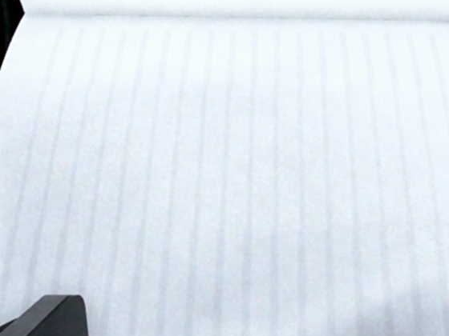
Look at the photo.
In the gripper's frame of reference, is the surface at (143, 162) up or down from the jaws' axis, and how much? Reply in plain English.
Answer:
In the eye-in-hand camera, the up/down gap between the gripper's aim and the surface at (143, 162) is 3.3cm up.
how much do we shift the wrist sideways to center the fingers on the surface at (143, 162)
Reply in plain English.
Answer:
Relative to the jaws, the side-to-side position of the surface at (143, 162) is 4.1cm to the left.
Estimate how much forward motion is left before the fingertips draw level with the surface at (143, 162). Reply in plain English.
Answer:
Projected onto the approach axis, the distance from the fingertips to the surface at (143, 162) comes to 4.2cm.
